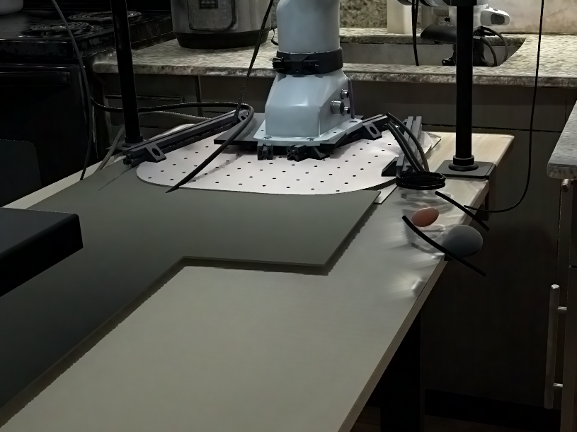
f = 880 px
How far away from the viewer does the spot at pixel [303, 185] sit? 1.35 metres.
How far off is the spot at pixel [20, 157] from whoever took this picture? 2.13 metres.
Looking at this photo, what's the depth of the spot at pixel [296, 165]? 1.46 metres.
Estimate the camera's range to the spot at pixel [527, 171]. 1.76 metres.
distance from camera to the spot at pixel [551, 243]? 1.79 metres.
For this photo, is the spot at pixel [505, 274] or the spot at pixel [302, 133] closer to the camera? The spot at pixel [302, 133].
